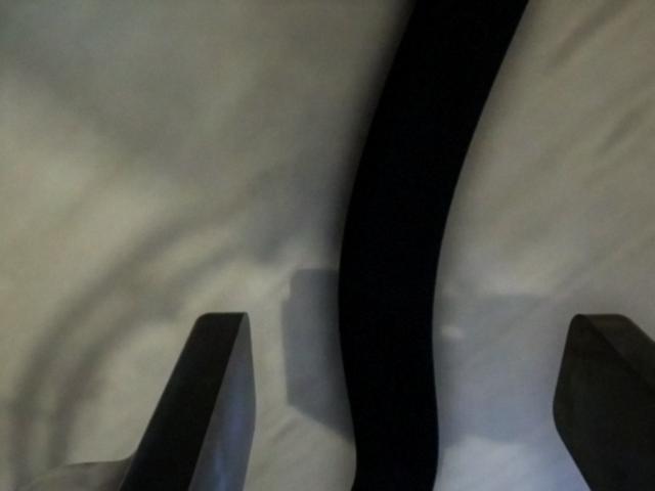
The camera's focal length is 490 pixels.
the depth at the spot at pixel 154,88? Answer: Approximately 8.2 centimetres.
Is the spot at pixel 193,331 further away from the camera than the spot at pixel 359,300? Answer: No.
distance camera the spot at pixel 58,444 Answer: Approximately 11.2 centimetres.
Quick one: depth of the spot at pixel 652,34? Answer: Approximately 7.7 centimetres.
